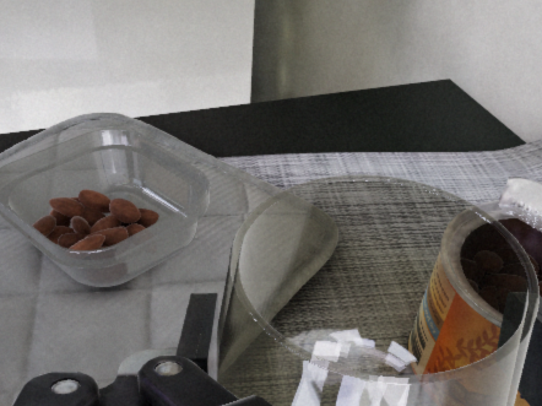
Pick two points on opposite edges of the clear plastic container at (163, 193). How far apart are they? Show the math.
Physical size ≈ 8.8 cm
Opposite edges: (29, 241), (187, 162)
Size in the image = sqrt((187 - 29)^2 + (241 - 162)^2) = 177 px
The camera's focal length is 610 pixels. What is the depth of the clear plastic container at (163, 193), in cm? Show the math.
Depth = focal length * physical size / size in the image = 610 * 8.8 / 177 = 30.3 cm
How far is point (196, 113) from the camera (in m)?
0.440
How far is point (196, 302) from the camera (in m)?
0.152
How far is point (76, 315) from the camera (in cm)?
27.7
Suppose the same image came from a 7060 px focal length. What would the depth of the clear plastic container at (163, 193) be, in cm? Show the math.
Depth = focal length * physical size / size in the image = 7060 * 8.8 / 177 = 351.0 cm
